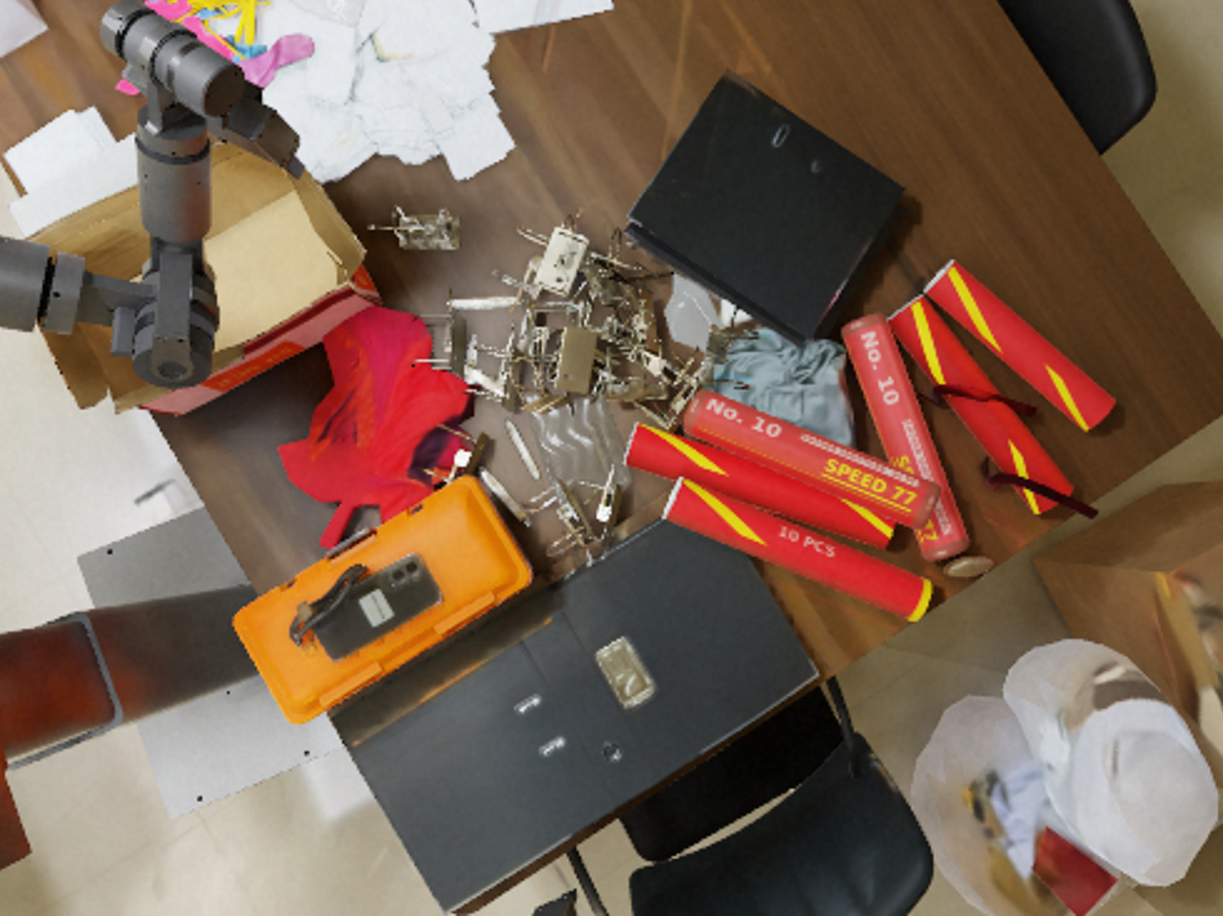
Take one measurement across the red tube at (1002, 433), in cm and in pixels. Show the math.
Real size ~ 38.0 cm
Endpoints: (906, 308), (1057, 504)
Apparent size = sqrt((1057 - 906)**2 + (504 - 308)**2) = 247 px
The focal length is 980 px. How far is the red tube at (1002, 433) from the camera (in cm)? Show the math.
Depth = focal length * real size / apparent size = 980 * 38.0 / 247 = 150.8 cm
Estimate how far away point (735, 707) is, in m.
1.477
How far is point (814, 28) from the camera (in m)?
1.642
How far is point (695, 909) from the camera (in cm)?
161.1
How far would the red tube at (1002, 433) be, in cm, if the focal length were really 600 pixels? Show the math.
Depth = focal length * real size / apparent size = 600 * 38.0 / 247 = 92.3 cm
